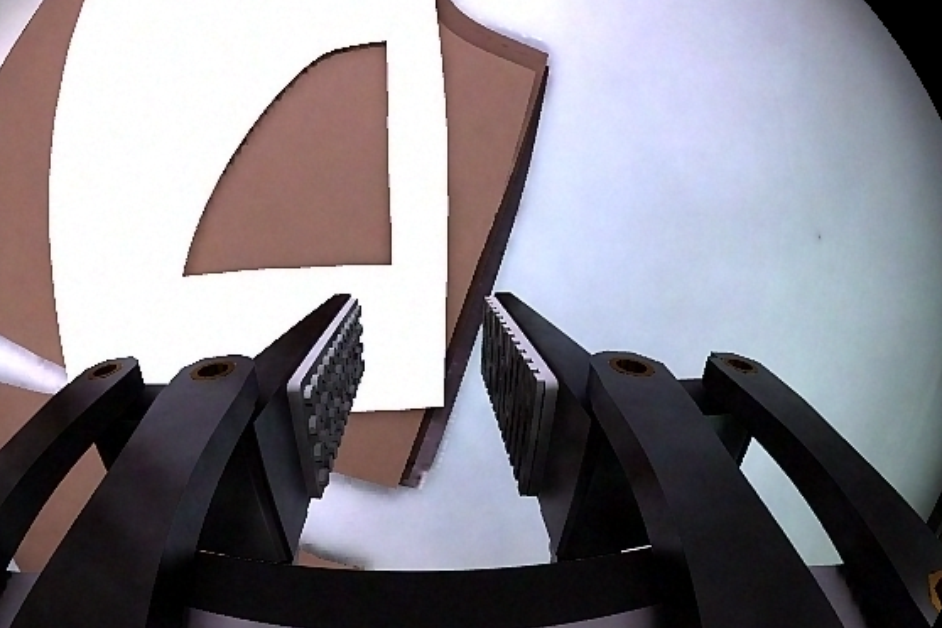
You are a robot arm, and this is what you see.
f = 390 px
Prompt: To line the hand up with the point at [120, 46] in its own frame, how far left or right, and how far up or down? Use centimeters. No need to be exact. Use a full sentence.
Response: In the tool frame, pointing the fingers straight at the point at [120, 46] calls for a shift of 22 centimetres left and 19 centimetres up.

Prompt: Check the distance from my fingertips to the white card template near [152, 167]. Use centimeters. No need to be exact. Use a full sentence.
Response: The white card template is located 23 centimetres from the end effector's fingertips.

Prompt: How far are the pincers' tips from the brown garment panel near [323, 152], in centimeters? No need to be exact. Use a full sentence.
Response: The Euclidean distance from the gripper fingertips to the brown garment panel near [323, 152] is 15 centimetres.

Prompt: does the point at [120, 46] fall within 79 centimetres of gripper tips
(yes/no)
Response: yes

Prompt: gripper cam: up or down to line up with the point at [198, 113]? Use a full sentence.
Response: Per the wrist feed, pointing the jaws at the point at [198, 113] needs a move up.

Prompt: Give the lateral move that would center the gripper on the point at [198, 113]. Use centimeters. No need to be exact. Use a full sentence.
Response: The lateral offset of the point at [198, 113] from the gripper fingertips is 14 centimetres left.

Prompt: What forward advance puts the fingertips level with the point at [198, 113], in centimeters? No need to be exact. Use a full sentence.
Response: The approach depth from the fingertips to the point at [198, 113] is about 13 centimetres.

